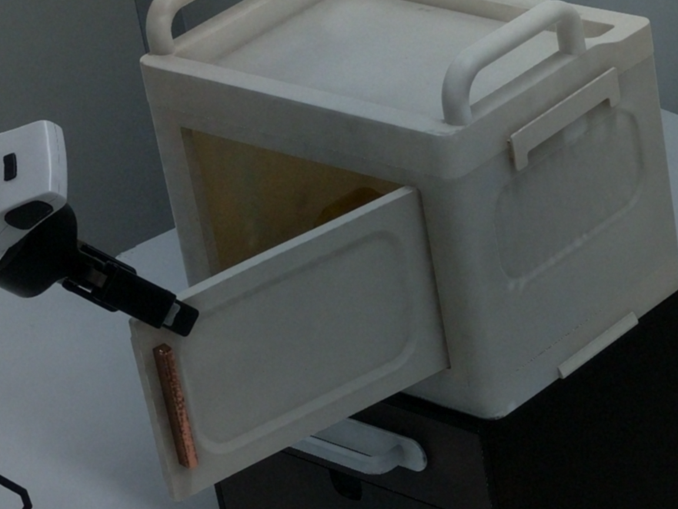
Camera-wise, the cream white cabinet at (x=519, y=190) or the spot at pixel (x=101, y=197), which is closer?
The cream white cabinet at (x=519, y=190) is the nearer one.
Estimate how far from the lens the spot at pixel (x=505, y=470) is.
2.3m or so.
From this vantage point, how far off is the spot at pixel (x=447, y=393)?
I'd estimate 2.4m.
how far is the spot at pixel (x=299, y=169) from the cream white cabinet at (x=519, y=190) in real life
Approximately 0.4m.
